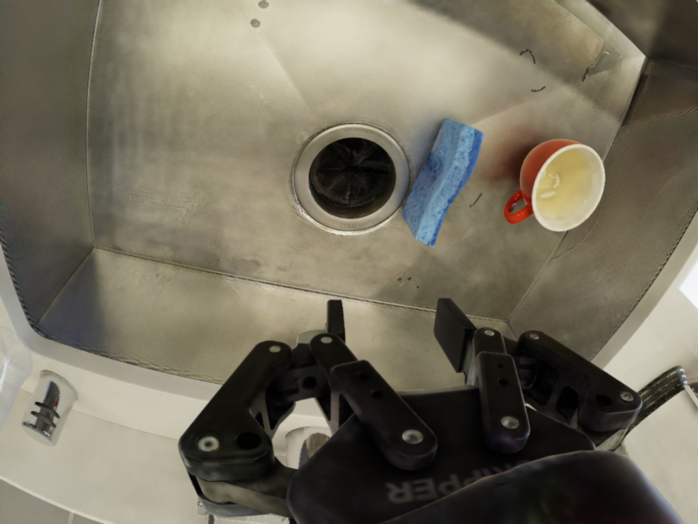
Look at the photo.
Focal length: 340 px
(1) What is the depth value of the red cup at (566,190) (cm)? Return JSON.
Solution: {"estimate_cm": 29}
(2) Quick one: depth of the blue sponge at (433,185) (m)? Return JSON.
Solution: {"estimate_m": 0.28}
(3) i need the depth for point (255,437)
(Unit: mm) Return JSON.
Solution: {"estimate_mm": 73}
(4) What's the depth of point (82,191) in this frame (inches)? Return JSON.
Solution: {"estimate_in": 11}
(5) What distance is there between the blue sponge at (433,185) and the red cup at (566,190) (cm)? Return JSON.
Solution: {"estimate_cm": 15}
